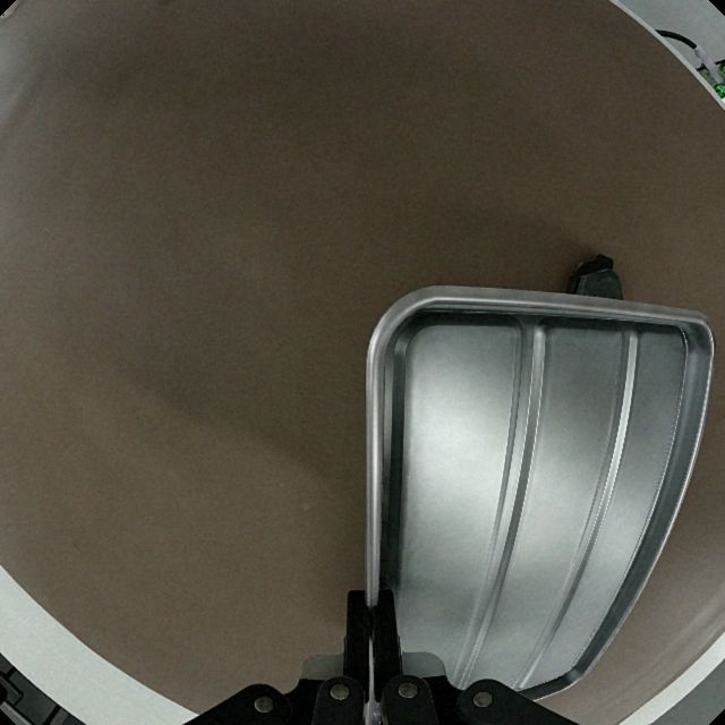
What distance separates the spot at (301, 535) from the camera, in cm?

Roughly 17.2 cm.

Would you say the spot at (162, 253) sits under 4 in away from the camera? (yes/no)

no

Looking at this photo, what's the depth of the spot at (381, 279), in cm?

The camera is 15.3 cm from the spot at (381, 279).

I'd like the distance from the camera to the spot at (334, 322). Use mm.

Estimated at 156 mm.

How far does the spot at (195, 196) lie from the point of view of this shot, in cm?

I'd estimate 14.8 cm.

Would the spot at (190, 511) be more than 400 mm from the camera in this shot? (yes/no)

no

